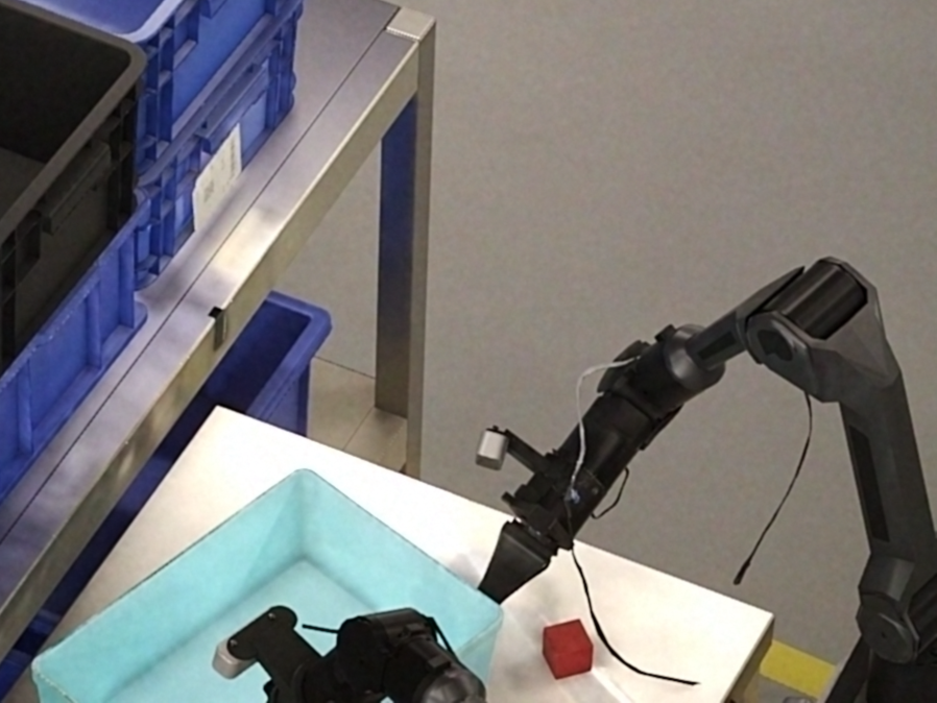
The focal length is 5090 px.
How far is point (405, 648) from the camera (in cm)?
384.5
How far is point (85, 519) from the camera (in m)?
4.352
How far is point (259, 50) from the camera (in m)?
4.540
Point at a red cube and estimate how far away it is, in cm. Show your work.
Position in the image: (559, 653)
Edge pixels: (561, 622), (574, 675)
Size in the image = √((574 - 561)² + (675 - 622)²) = 55 px
Physical size ≈ 4.6 cm
Distance = focal length · physical size / size in the image = 5090 · 4.6 / 55 = 425.7 cm
